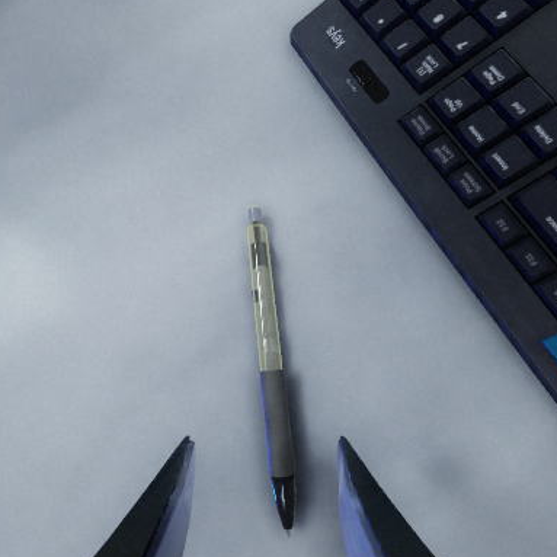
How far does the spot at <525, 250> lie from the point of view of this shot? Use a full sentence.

From where the picture was taken, the spot at <525, 250> is about 146 mm away.

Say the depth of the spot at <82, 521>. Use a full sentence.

Relative to the camera, the spot at <82, 521> sits at a depth of 123 mm.

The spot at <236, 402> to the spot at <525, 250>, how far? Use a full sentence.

A string stretched from the spot at <236, 402> to the spot at <525, 250> would measure 144 mm.

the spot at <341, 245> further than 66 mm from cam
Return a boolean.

True

